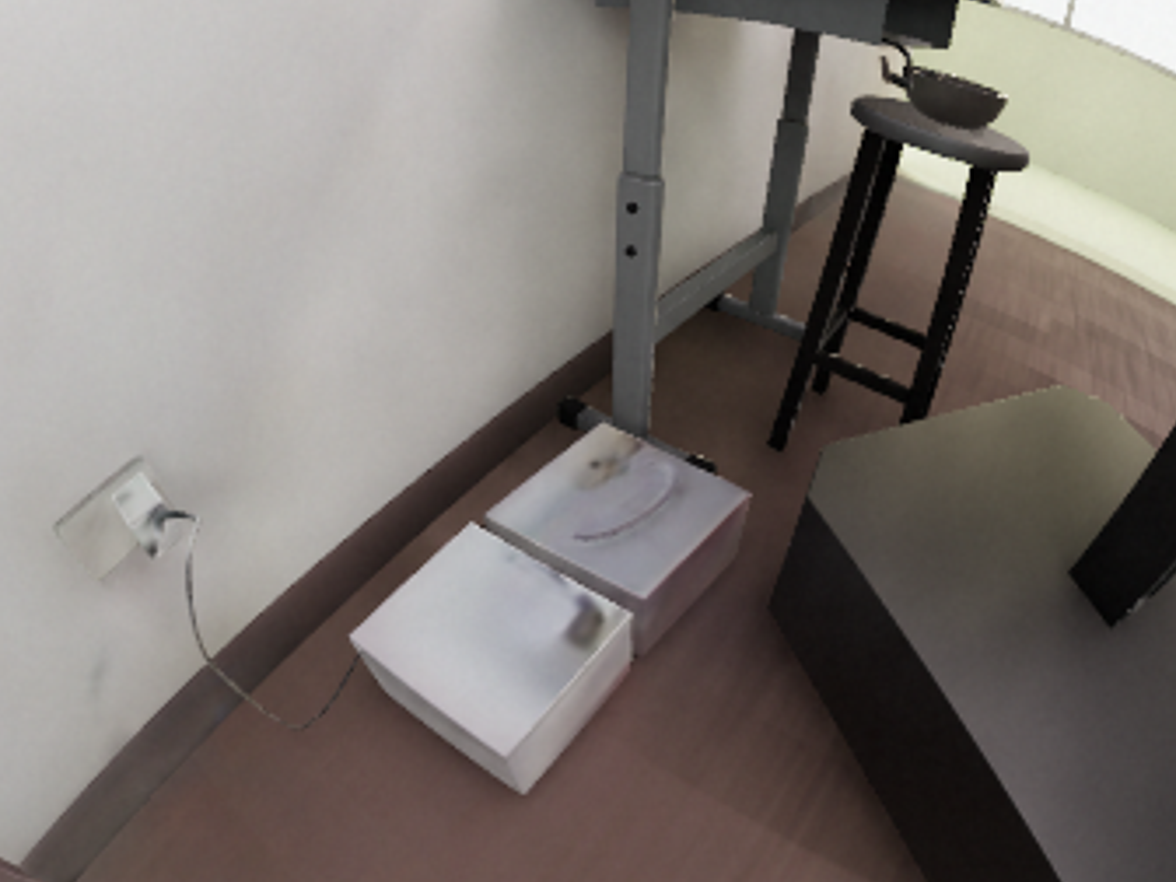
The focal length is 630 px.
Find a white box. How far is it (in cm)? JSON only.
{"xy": [558, 663], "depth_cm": 61.4}
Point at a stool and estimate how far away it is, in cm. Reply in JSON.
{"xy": [869, 110], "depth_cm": 64.1}
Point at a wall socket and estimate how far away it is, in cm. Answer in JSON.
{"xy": [131, 509], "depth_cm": 41.5}
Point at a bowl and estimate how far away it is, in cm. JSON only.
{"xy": [957, 99], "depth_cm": 59.1}
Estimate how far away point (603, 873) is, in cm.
58.4
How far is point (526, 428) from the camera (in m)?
1.012
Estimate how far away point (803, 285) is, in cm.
148.2
